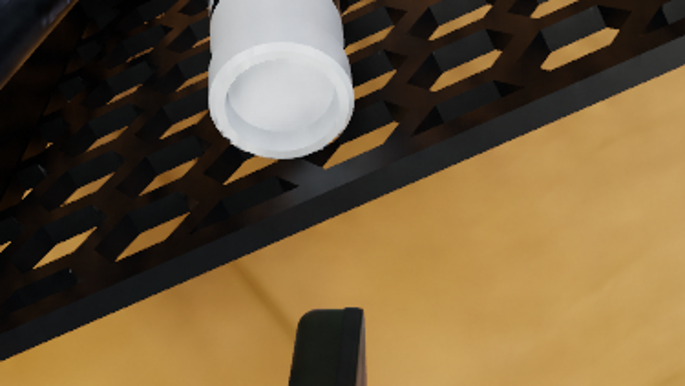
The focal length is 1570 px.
What's the depth to the point at (616, 231)?
1: 13.5 in
2: 2.9 in
3: 29.1 in
4: 6.3 in
1
how far away is the point at (441, 138) from the point at (8, 295)
1: 1.2 in
2: 2.5 in
2
how far is it the point at (274, 149) to the point at (607, 59)
1: 1.1 in
2: 2.7 in
3: 1.7 in
4: 4.1 in
3
